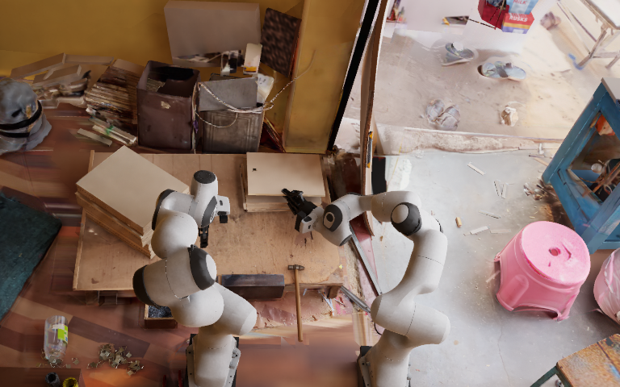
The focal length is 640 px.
please estimate depth for the surface at column 267, row 166
In centimetres, please. Tell me briefly.
Answer: Maybe 271cm.
what is distance of the hammer near column 298, row 305 to the camera
In centimetres, please. Tell me briefly.
Answer: It's about 237cm away.
how far is it the hammer near column 298, row 305 to the stacked boards near column 113, row 187
In centimetres, please. Tell me briefly.
Answer: Approximately 81cm.
depth from camera for the pink plastic stool near column 555, row 263
In centimetres, please. Tell me briefly.
Answer: Looks like 270cm.
Which is the more faraway one, the stacked boards near column 113, row 187 or the beige wooden board near column 286, row 170? Tell me briefly.
Answer: The beige wooden board, by depth.
Please tell me the depth of the dark metal bar near column 267, row 286 as seen from the camera. In centimetres, please. Tell me briefly.
Answer: That's 241cm.
Camera distance of the surface at column 256, row 85 in centimetres? Tell me briefly.
Answer: The depth is 272cm.
